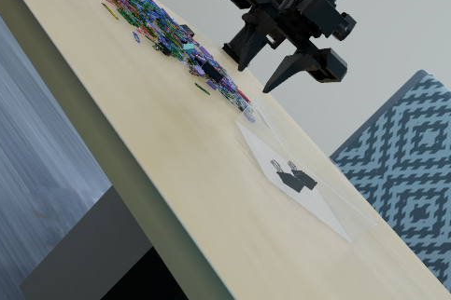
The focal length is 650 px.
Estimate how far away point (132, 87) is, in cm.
56.6
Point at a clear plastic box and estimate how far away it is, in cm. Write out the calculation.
Position in the image: (273, 135)
Edge pixels: (238, 116), (368, 228)
Span in pixels = √((368 - 238)² + (228 - 116)²) = 172 px
Real span ≈ 20.4 cm
Depth = focal length × real span / span in pixels = 650 × 20.4 / 172 = 77.1 cm
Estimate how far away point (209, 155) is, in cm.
58.7
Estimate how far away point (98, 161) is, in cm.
44.9
